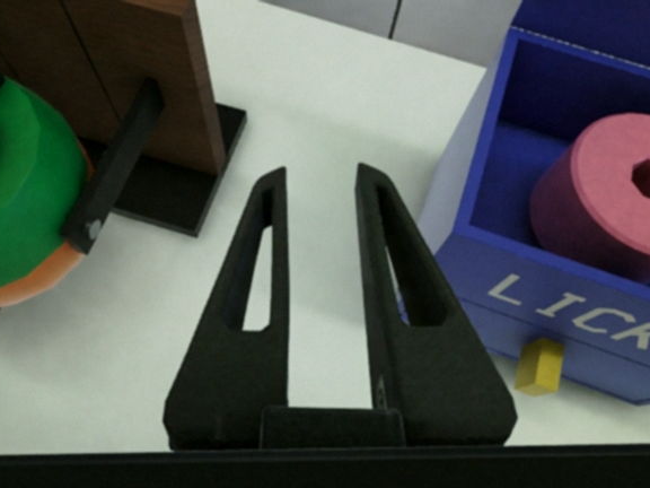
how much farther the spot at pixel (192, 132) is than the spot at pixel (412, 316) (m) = 0.197
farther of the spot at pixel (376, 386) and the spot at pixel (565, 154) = spot at pixel (565, 154)
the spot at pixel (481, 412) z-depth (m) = 0.070
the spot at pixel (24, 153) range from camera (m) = 0.211
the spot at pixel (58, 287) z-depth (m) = 0.317
